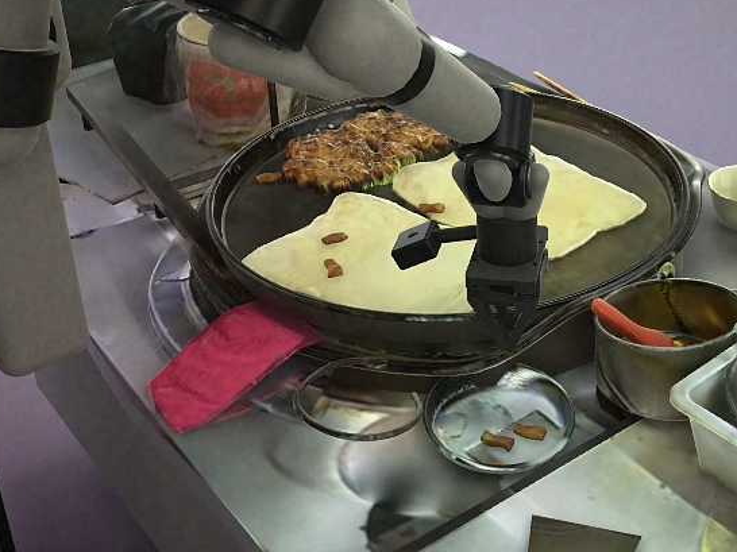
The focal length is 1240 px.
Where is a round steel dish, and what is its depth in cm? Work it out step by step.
Position in the image: (504, 408)
Endpoints: (428, 433), (573, 407)
Size in pixels = √((573 − 428)² + (433 − 407)²) = 147 px
Physical size ≈ 14.9 cm
Depth = focal length × physical size / size in pixels = 1240 × 14.9 / 147 = 125.7 cm
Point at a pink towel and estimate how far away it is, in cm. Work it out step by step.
Position in the image: (223, 358)
Endpoints: (156, 409), (290, 315)
Size in pixels = √((290 − 156)² + (409 − 315)²) = 164 px
Physical size ≈ 17.0 cm
Depth = focal length × physical size / size in pixels = 1240 × 17.0 / 164 = 128.5 cm
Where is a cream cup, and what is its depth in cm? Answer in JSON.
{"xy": [736, 192], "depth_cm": 161.4}
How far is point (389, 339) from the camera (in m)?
1.292
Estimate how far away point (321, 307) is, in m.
1.290
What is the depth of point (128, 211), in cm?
167.9
